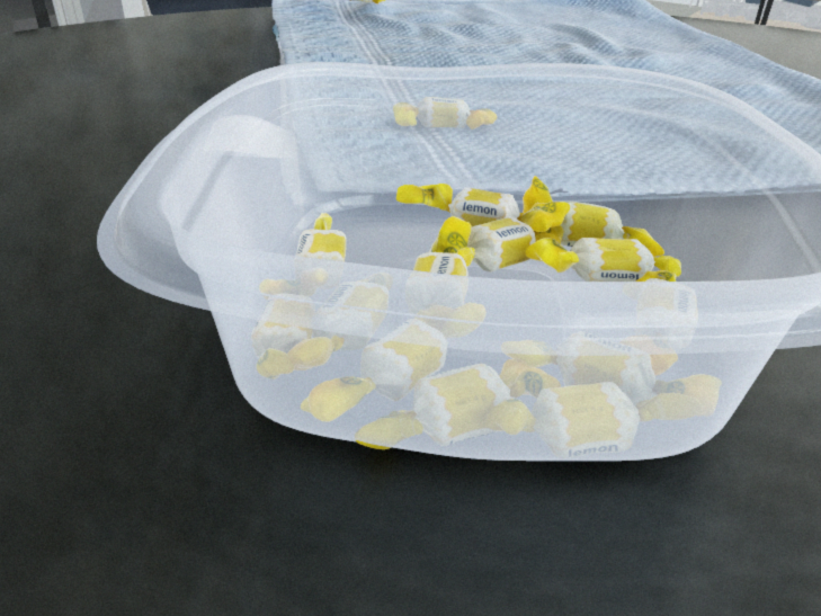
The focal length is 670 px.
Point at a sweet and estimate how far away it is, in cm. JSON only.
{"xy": [616, 258], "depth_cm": 21.6}
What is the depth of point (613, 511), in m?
0.15
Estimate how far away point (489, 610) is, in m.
0.13
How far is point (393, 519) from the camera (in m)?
0.14
